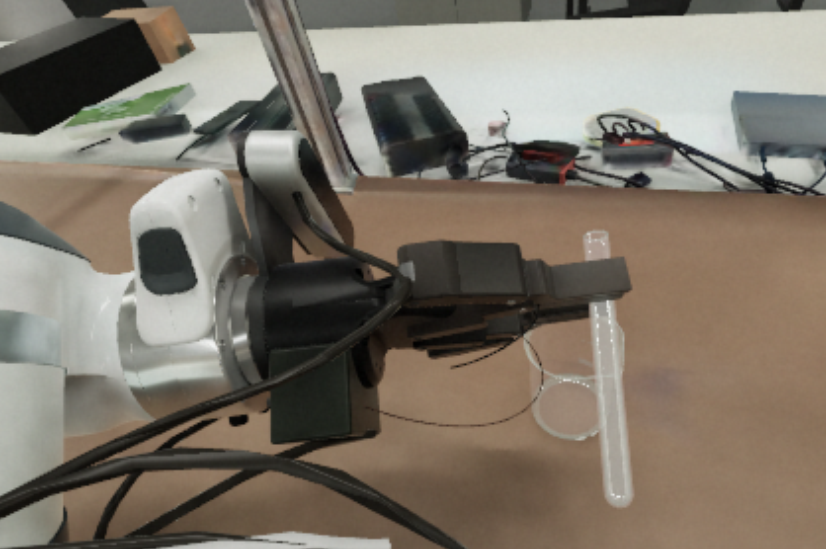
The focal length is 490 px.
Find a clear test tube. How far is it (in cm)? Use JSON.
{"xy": [605, 407], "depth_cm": 25.8}
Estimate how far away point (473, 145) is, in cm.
81.9
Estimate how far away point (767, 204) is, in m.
0.61
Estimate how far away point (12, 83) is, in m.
1.01
